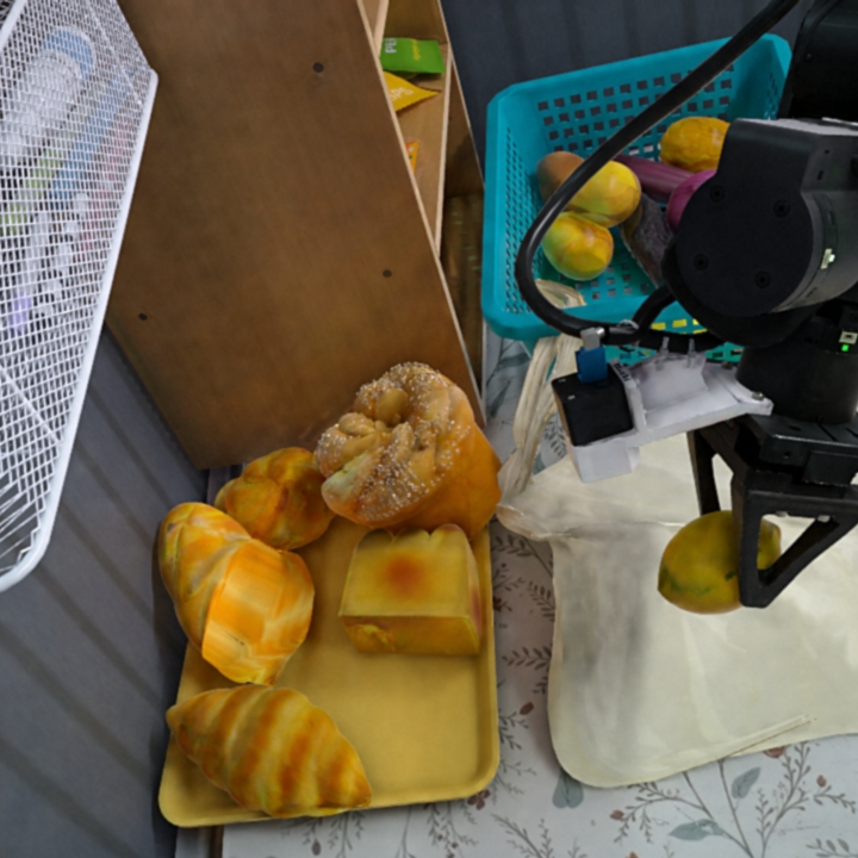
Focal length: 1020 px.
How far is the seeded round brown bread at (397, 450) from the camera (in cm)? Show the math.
Physical size ≈ 12.8 cm
Edges: (350, 410), (485, 524)
Size in the image = √((485 - 350)² + (524 - 410)²) = 177 px
Distance from the camera = focal length × physical size / size in the image = 1020 × 12.8 / 177 = 73.8 cm
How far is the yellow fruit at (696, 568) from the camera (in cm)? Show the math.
Physical size ≈ 4.7 cm
Edges: (691, 522), (701, 614)
Size in the image = √((701 - 691)² + (614 - 522)²) = 93 px
Distance from the camera = focal length × physical size / size in the image = 1020 × 4.7 / 93 = 51.5 cm
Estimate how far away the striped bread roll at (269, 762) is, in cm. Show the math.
Physical size ≈ 8.2 cm
Edges: (257, 684), (278, 817)
Size in the image = √((278 - 257)² + (817 - 684)²) = 135 px
Distance from the camera = focal length × physical size / size in the image = 1020 × 8.2 / 135 = 62.0 cm
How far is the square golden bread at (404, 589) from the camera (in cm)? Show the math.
Physical size ≈ 9.1 cm
Edges: (344, 589), (480, 589)
Size in the image = 480 - 344 = 136 px
Distance from the camera = focal length × physical size / size in the image = 1020 × 9.1 / 136 = 68.2 cm
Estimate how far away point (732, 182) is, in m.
0.388
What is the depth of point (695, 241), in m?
0.404
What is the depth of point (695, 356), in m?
0.470
